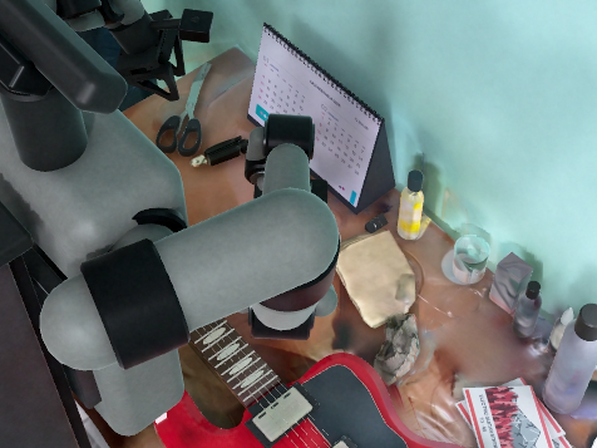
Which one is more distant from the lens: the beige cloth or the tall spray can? the beige cloth
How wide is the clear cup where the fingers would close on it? roughly 5 centimeters
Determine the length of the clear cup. roughly 7 centimeters
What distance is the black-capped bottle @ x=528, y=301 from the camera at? roughly 152 centimeters
